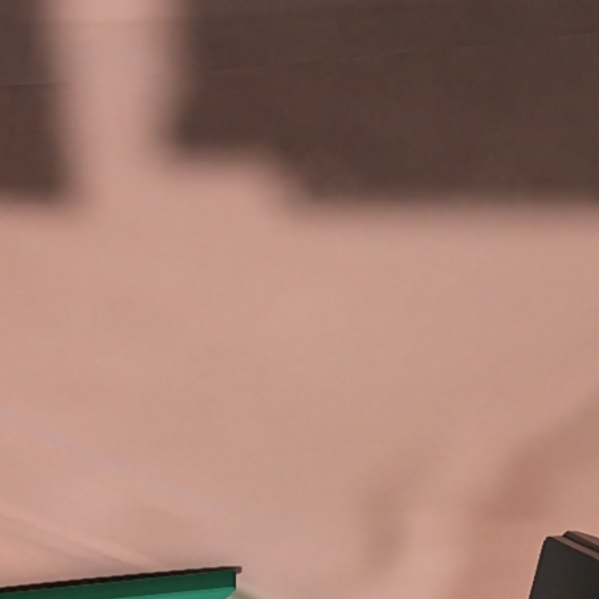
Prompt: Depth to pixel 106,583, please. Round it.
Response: Approximately 24 cm.

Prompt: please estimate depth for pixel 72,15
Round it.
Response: Approximately 17 cm.

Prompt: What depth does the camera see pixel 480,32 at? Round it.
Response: Approximately 17 cm.

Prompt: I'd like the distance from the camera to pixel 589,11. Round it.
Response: Approximately 17 cm.

